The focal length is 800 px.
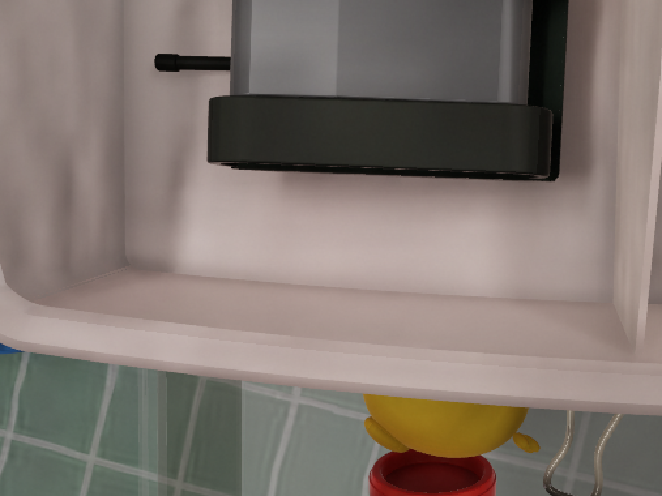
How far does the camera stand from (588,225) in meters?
0.12

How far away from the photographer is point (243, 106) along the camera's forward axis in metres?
0.11

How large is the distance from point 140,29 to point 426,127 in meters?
0.06

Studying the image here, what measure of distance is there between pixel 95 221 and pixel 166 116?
2.0cm

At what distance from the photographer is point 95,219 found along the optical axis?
12.9 cm

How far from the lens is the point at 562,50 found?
0.11 meters

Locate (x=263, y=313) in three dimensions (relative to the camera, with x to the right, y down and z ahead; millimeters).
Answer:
(-9, 9, 115)

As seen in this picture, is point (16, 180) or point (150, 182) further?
point (150, 182)

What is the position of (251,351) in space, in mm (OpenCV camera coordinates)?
(-10, 14, 107)

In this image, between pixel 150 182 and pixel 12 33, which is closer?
pixel 12 33

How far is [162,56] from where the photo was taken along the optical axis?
0.13 metres

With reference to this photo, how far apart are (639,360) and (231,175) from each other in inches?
2.75

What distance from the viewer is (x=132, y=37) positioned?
5.32 inches

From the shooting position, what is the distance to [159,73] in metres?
0.13

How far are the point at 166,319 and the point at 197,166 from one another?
0.104 feet

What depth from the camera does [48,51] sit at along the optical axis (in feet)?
0.39

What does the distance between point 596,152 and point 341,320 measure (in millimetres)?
47

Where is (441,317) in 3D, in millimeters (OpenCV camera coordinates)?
(16, 10, 115)

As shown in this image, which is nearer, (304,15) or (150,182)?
(304,15)

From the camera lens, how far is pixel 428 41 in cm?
10.3
